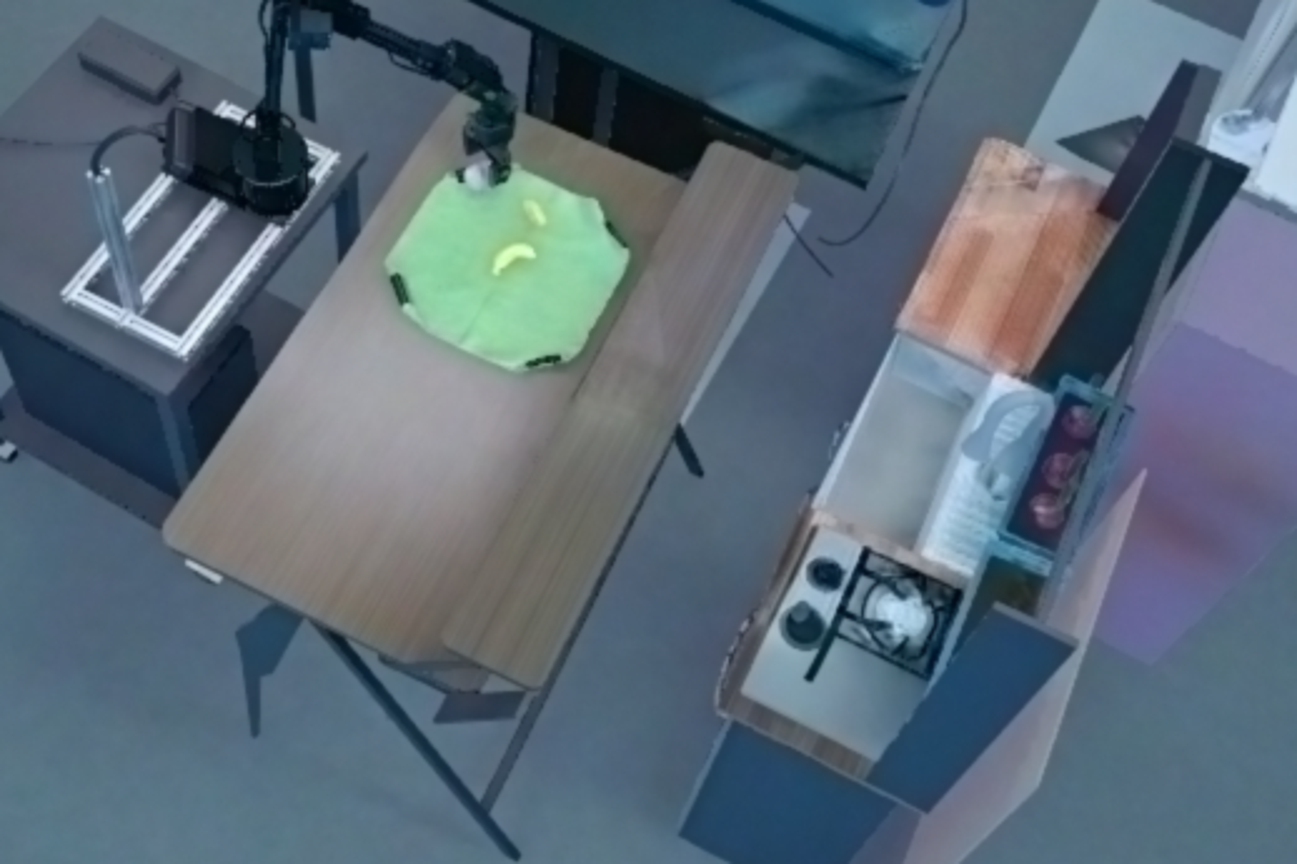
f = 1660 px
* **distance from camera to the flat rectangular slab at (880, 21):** 2.58 m
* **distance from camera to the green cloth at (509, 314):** 2.18 m
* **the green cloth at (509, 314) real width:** 0.29 m
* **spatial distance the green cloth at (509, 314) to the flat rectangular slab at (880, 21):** 0.83 m
